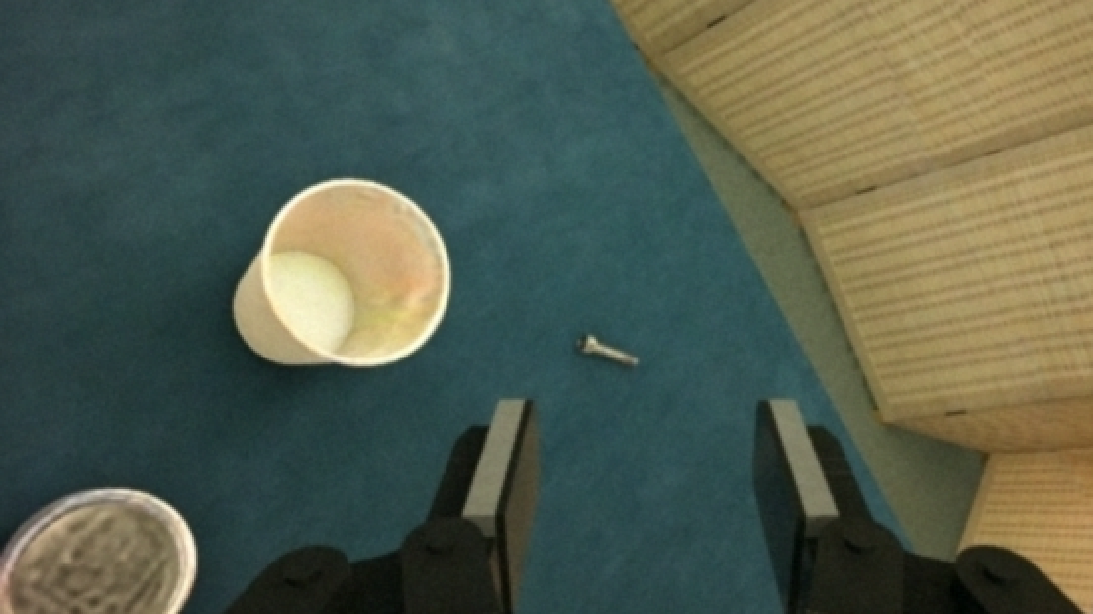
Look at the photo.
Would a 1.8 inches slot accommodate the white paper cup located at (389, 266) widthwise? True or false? False
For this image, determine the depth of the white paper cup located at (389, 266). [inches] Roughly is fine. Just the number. 15
